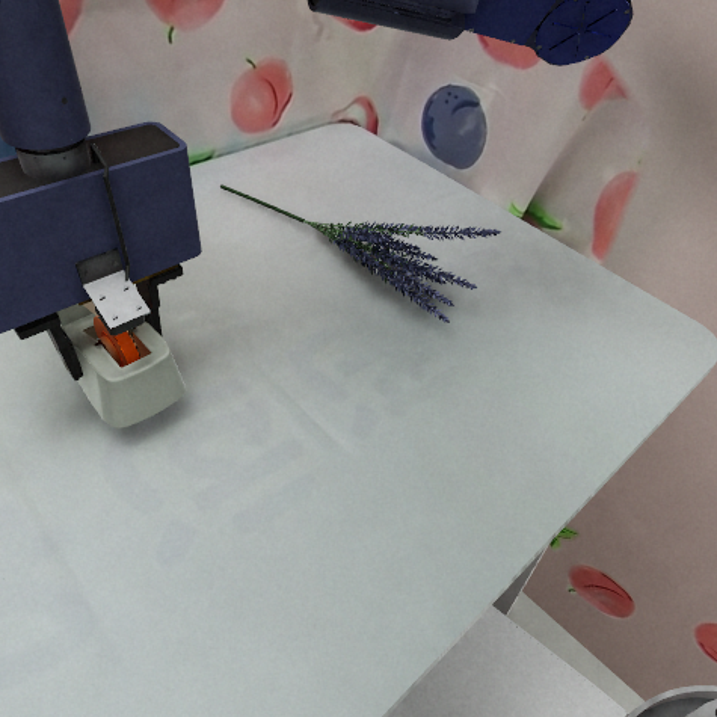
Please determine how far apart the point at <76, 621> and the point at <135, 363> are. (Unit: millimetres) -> Between the point at <76, 621> and the point at <135, 363>, the distance is 167 millimeters.
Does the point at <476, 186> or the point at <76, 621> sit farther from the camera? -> Of the point at <476, 186> and the point at <76, 621>, the one with the larger depth is the point at <476, 186>.
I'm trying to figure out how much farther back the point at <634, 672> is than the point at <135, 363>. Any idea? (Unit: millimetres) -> Behind the point at <135, 363>, at a greater camera distance, sits the point at <634, 672>, by 607 millimeters.
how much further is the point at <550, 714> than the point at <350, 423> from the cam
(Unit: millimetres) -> The distance from the camera to the point at <550, 714> minus the distance to the point at <350, 423> comes out to 243 millimeters.
